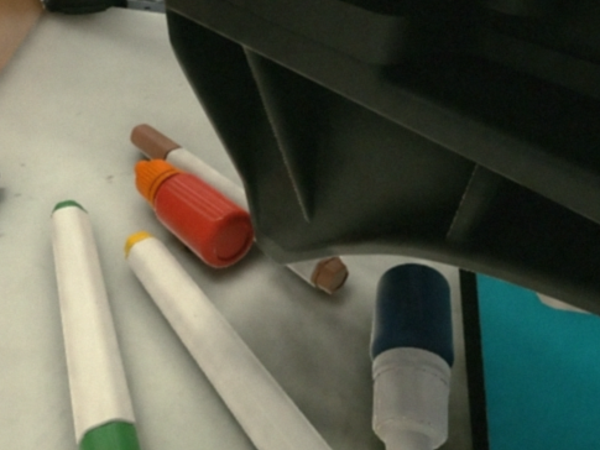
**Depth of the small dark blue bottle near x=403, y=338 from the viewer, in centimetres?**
10.4

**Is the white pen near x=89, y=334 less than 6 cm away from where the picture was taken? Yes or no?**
No

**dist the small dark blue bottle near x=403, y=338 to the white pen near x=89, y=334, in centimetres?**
8.0

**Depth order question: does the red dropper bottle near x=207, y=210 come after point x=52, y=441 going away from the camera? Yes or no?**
Yes

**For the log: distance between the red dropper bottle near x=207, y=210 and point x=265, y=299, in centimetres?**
3.4

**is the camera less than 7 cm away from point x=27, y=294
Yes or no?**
No

